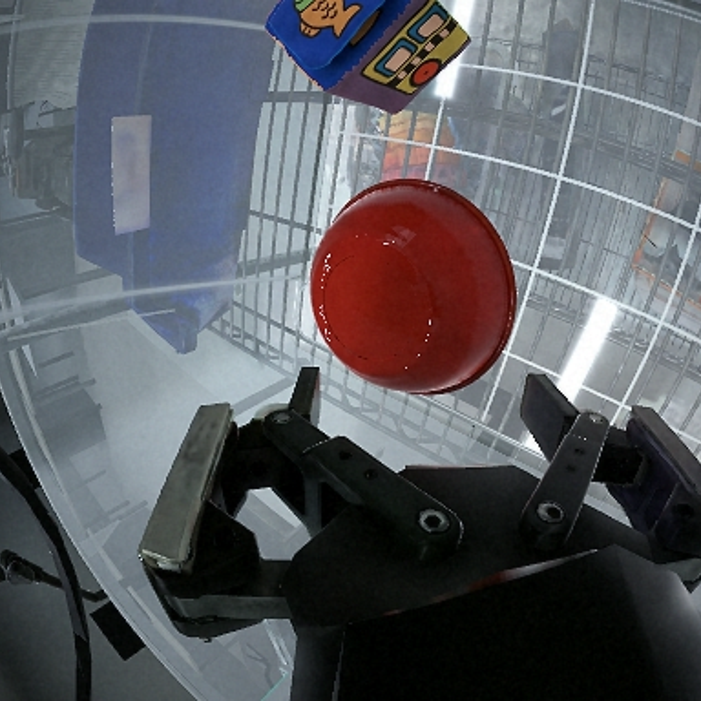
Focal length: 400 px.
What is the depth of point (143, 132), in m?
0.180
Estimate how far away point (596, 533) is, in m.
0.073
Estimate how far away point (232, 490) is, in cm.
11.2
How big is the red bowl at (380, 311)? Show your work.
Actual size ≈ 14.3 cm
Edge pixels: (413, 178), (413, 393)
Size in pixels = 393 - 178 = 215 px
